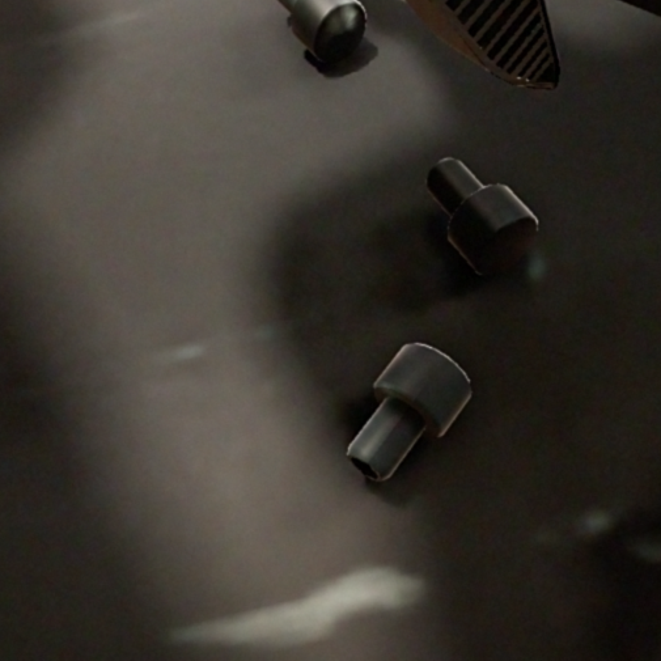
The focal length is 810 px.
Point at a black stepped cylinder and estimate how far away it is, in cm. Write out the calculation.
Pixel: (495, 240)
Edge pixels: (434, 166), (518, 259)
Size in pixels = √((518 - 434)² + (259 - 166)²) = 125 px
Real size ≈ 3.4 cm
Depth = focal length × real size / size in pixels = 810 × 3.4 / 125 = 22.0 cm
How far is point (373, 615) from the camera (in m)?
0.18
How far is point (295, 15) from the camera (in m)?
0.25
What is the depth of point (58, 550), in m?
0.20
